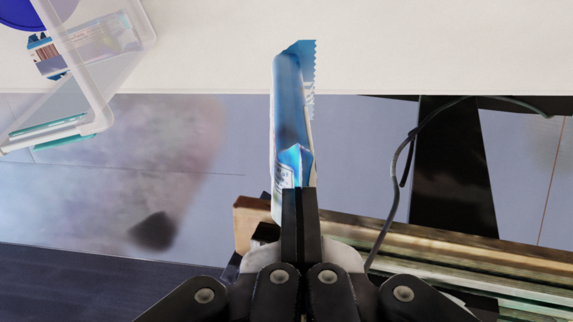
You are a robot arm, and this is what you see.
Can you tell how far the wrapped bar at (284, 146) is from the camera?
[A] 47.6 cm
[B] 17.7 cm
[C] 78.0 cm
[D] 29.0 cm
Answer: [B] 17.7 cm
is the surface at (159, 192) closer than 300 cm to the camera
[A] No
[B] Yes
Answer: [B] Yes
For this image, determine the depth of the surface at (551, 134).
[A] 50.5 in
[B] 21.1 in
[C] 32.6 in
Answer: [A] 50.5 in
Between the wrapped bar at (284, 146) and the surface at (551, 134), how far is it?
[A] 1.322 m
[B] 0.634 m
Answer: [A] 1.322 m
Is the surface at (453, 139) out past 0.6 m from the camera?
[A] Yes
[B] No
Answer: [A] Yes
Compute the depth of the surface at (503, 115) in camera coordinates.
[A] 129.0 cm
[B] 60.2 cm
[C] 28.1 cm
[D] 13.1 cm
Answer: [A] 129.0 cm
